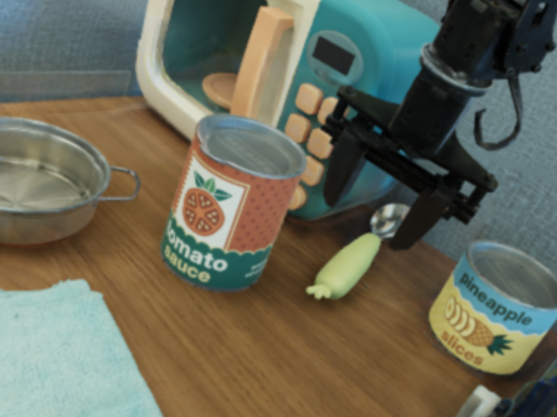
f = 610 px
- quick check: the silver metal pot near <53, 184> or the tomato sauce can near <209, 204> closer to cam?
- The tomato sauce can, by the look of it.
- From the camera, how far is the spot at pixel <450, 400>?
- That's 345mm.
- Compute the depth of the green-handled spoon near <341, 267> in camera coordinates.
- That's 390mm.
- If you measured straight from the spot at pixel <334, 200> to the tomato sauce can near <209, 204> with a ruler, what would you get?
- Close to 79mm.
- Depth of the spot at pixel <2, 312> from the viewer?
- I'd say 286mm.
